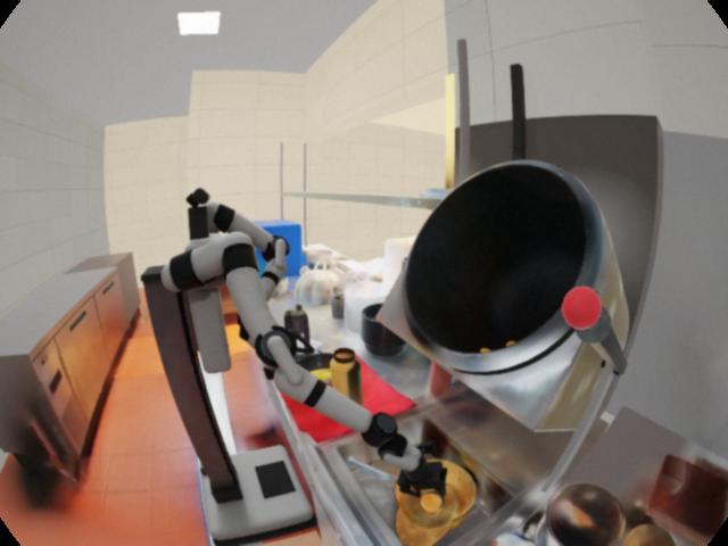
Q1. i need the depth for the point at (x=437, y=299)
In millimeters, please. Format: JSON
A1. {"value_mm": 675}

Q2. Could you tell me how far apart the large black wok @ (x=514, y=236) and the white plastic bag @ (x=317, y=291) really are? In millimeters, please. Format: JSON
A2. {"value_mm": 1079}

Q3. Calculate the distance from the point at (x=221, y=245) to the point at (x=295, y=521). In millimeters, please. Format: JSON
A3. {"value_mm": 1152}

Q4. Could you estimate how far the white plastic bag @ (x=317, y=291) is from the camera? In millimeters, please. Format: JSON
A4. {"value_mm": 1562}

